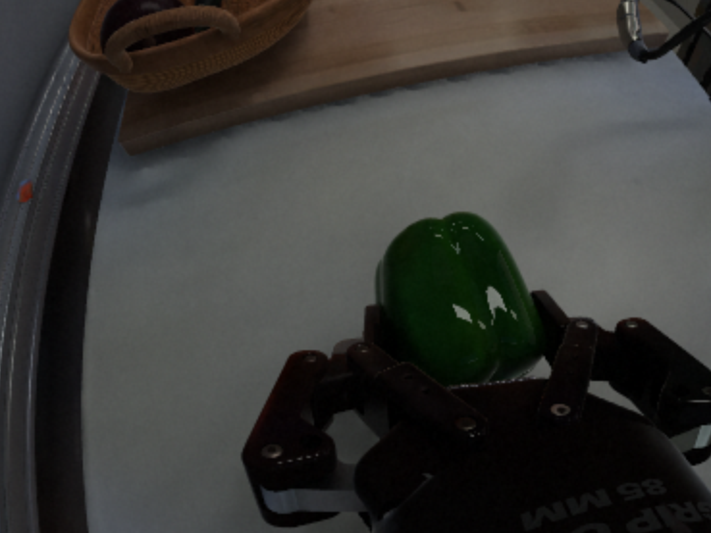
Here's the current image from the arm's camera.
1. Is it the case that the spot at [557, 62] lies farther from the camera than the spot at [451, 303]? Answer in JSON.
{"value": true}
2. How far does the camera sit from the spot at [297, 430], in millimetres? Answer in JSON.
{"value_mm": 116}
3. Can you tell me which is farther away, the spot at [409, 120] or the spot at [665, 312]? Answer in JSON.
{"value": "spot at [409, 120]"}
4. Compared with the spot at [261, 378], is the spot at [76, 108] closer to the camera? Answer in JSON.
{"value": false}
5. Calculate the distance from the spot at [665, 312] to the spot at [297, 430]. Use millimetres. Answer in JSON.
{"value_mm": 268}
